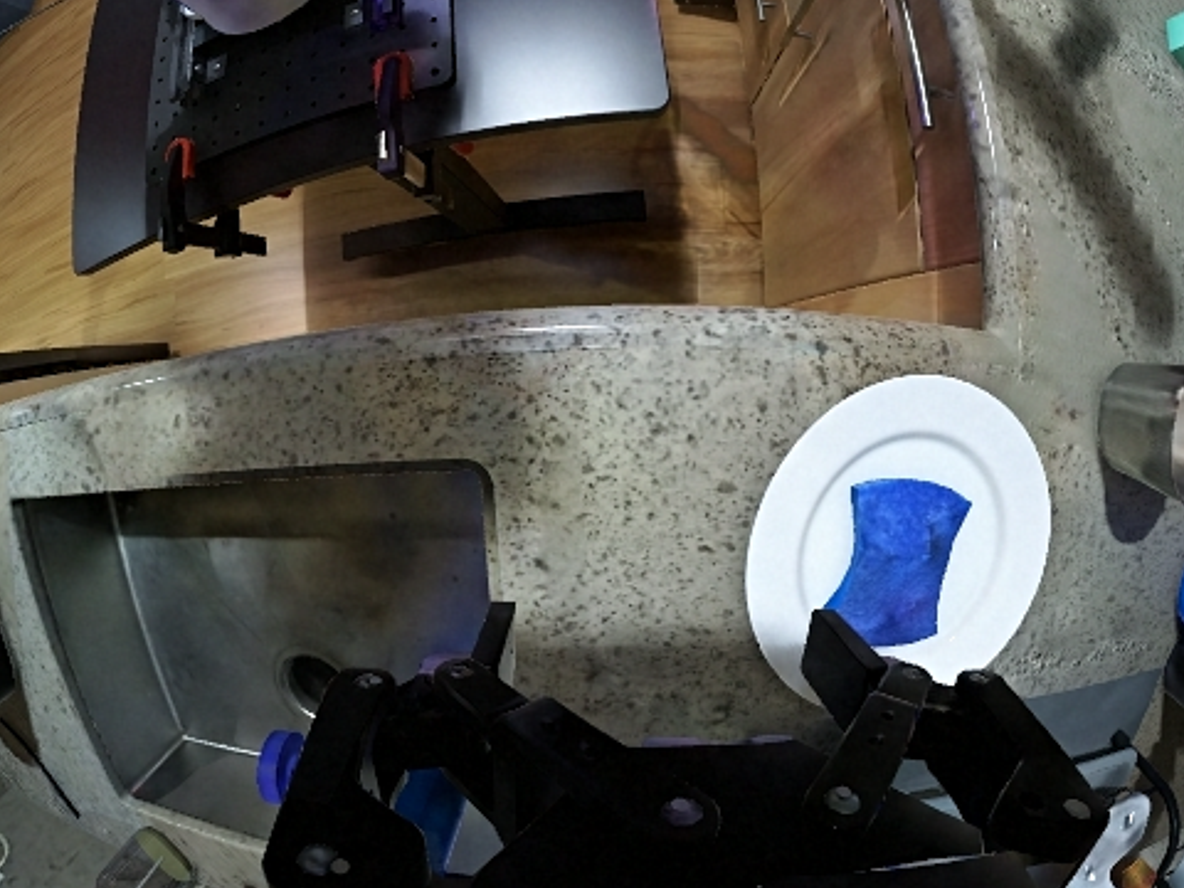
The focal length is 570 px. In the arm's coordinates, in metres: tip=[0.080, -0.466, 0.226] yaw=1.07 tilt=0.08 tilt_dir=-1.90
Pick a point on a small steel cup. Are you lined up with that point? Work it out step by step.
Small steel cup: at (1145, 427)
Spot straight below the gripper: (642, 493)
Gap right in the picture ≈ 0.324 m
Gap up in the picture ≈ 0.081 m
Picture right, in the arm's axes = (cos(yaw), sin(yaw)) = (cos(1.07), sin(1.07)) = (0.480, 0.877)
Picture up, in the arm's axes = (-sin(yaw), cos(yaw)) = (-0.877, 0.480)
Move = gap right × picture right + gap up × picture up = 0.324 × (0.480, 0.877) + 0.081 × (-0.877, 0.480) = (0.084, 0.323) m
Target = tip + move = (0.080, -0.466) + (0.084, 0.323) = (0.164, -0.143) m
Distance to move = √(0.084² + 0.323²) = 0.334 m
Lined up (within 0.02 m)? 0.334 ≥ 0.02, so no
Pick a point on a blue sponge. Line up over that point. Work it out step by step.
Blue sponge: at (901, 543)
Spot straight below the gripper: (642, 493)
Gap right in the picture ≈ 0.154 m
Gap up in the picture ≈ -0.014 m
Picture right, in the arm's axes = (cos(yaw), sin(yaw)) = (cos(1.07), sin(1.07)) = (0.480, 0.877)
Picture up, in the arm's axes = (-sin(yaw), cos(yaw)) = (-0.877, 0.480)
Move = gap right × picture right + gap up × picture up = 0.154 × (0.480, 0.877) + (-0.014) × (-0.877, 0.480) = (0.086, 0.128) m
Target = tip + move = (0.080, -0.466) + (0.086, 0.128) = (0.166, -0.338) m
Distance to move = √(0.086² + 0.128²) = 0.154 m
Lined up before moving (within 0.02 m)? 0.154 ≥ 0.02, so no
